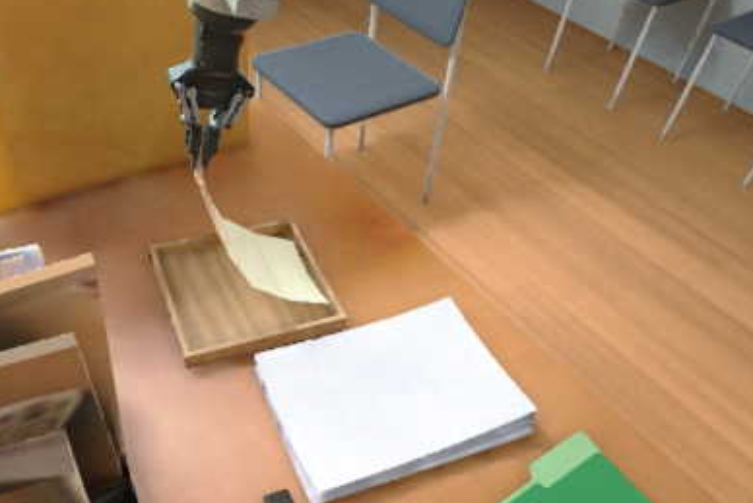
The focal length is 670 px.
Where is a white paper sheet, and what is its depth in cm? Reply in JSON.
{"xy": [330, 416], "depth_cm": 83.5}
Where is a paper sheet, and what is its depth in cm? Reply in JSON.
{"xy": [264, 267], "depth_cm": 94.6}
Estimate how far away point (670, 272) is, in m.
2.25
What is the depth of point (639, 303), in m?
2.14
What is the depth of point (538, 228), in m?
2.37
